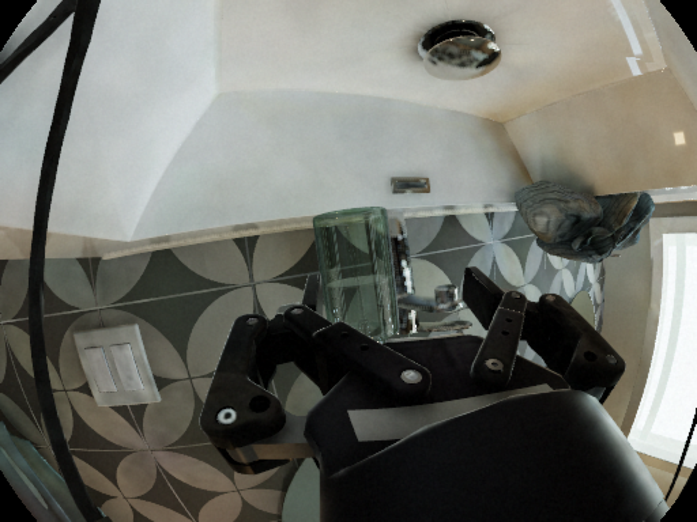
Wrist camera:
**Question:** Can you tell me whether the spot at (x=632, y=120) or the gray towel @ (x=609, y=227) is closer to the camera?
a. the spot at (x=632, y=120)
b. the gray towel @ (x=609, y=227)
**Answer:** a

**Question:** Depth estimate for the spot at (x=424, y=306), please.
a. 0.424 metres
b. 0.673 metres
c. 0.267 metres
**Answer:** c

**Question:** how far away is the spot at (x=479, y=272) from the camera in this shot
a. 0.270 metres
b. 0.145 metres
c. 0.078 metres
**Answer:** b

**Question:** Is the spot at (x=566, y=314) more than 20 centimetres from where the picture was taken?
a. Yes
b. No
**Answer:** b

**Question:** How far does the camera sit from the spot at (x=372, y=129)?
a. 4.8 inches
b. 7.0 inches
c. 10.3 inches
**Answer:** c

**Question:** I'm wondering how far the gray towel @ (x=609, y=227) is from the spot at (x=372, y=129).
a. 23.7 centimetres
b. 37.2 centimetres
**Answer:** b

